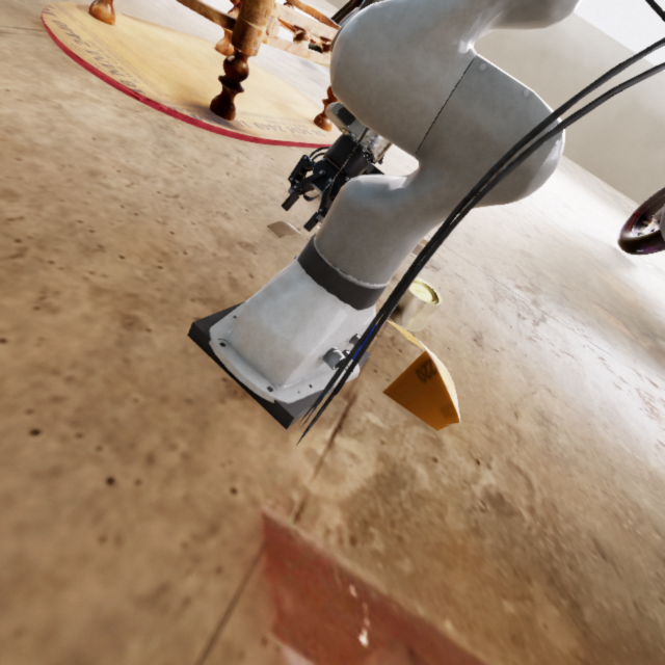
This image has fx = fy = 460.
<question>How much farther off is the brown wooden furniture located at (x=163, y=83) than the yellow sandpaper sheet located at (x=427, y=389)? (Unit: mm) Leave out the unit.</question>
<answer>444</answer>
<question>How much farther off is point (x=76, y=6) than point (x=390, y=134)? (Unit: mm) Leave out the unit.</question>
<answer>748</answer>
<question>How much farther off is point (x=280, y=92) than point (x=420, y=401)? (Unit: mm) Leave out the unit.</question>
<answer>913</answer>
